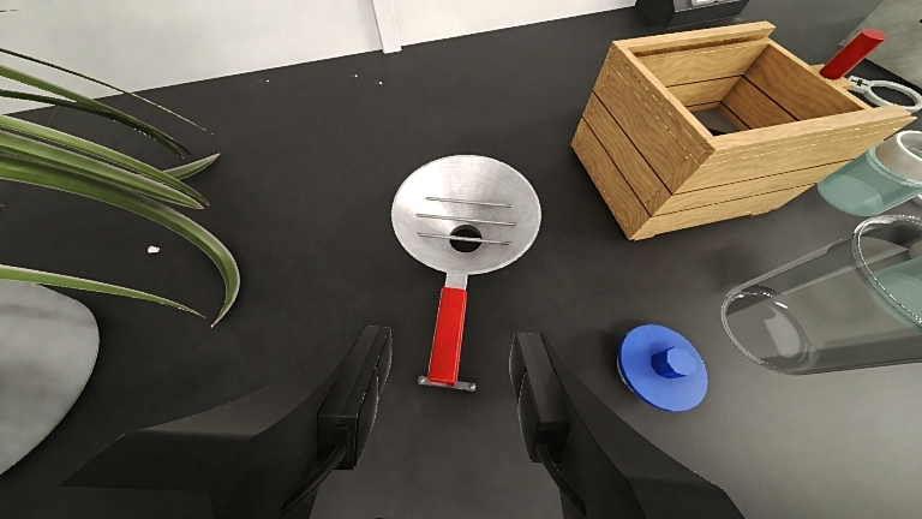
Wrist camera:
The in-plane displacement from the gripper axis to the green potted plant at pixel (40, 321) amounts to 10.7 inches to the left and 1.0 inches down.
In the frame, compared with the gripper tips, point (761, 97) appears higher.
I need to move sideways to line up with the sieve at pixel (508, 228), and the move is 1.6 inches to the right.
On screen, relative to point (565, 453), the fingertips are higher.
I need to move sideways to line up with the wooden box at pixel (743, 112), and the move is 11.0 inches to the right.
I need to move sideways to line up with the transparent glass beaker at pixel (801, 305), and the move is 8.0 inches to the right.
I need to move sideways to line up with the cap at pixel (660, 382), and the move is 5.2 inches to the right.
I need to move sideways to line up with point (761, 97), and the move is 11.1 inches to the right.
